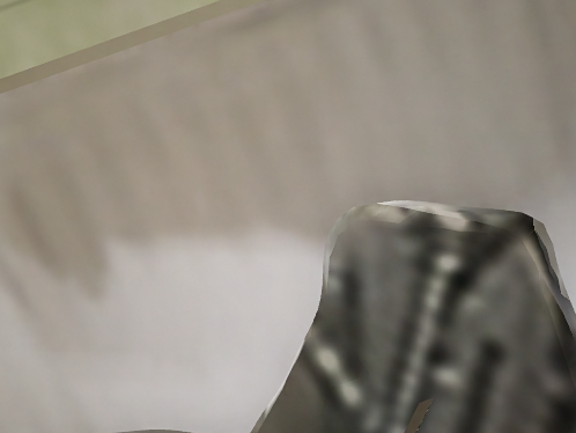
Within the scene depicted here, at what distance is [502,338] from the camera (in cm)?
6.8

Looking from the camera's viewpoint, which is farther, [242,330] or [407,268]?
[242,330]

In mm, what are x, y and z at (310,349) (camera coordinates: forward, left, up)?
(76, -2, -11)

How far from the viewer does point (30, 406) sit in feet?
0.428

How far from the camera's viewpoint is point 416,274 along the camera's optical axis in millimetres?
70

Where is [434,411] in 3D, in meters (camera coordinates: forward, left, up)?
(0.072, -0.011, -0.015)

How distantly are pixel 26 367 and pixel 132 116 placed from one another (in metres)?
0.040

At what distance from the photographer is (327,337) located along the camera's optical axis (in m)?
0.076

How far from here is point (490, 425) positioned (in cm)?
7.0

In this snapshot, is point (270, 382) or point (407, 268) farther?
point (270, 382)

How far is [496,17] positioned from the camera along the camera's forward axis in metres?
0.111

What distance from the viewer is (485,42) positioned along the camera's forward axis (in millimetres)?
112

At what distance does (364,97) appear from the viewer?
11.4cm

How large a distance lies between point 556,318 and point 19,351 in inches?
3.32

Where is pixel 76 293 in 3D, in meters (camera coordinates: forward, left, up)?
(0.124, 0.028, -0.010)

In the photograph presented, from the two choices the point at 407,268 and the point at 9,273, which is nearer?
the point at 407,268

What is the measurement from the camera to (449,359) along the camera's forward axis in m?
0.070

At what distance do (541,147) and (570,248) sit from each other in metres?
0.015
